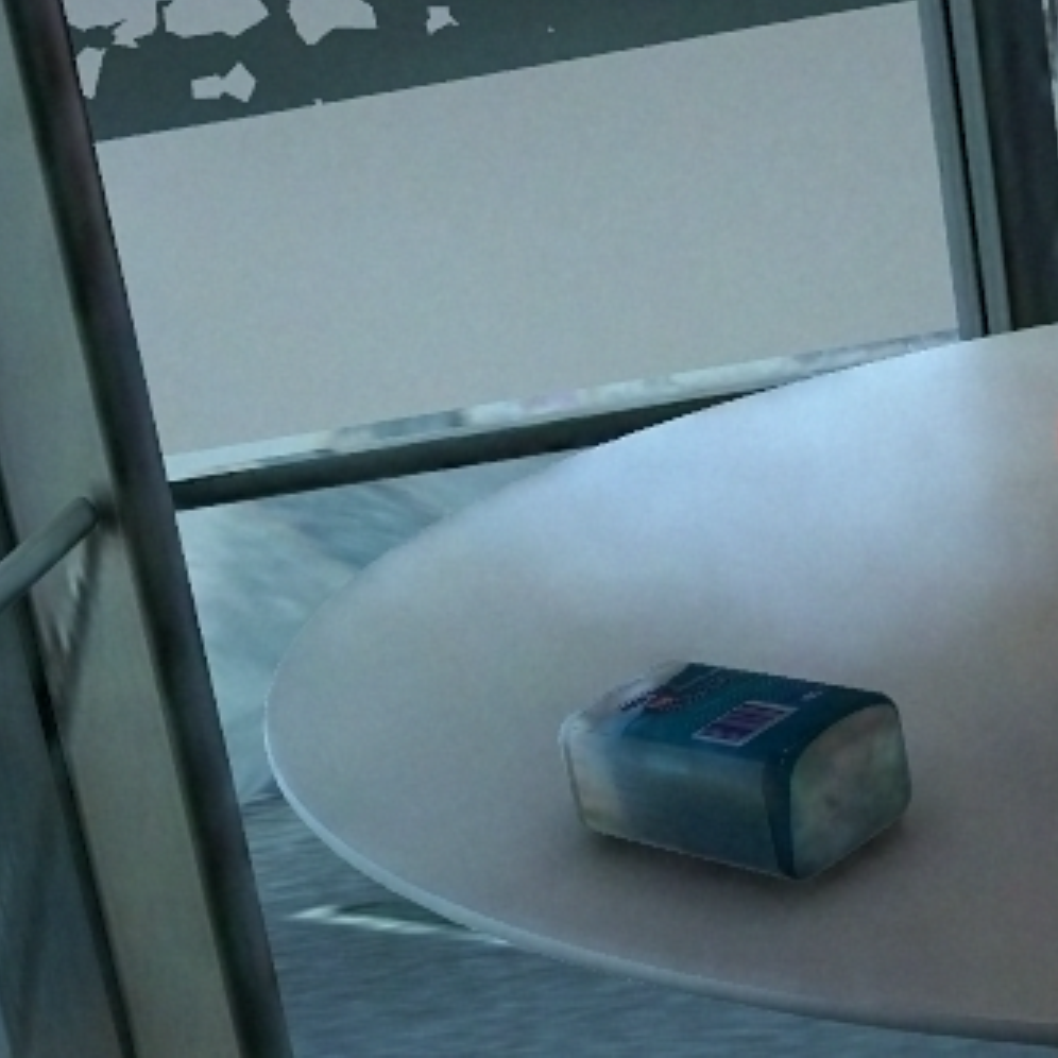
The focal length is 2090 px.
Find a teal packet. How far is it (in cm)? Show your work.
Location: (785, 779)
Opposite edges: (561, 740), (910, 798)
Size in pixels = sqrt((910 - 561)**2 + (798 - 740)**2) = 354 px
Physical size ~ 10.6 cm
Depth = focal length * physical size / size in pixels = 2090 * 10.6 / 354 = 62.6 cm
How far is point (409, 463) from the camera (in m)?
1.972
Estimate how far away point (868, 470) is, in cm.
103.2
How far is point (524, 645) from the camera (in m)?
0.850
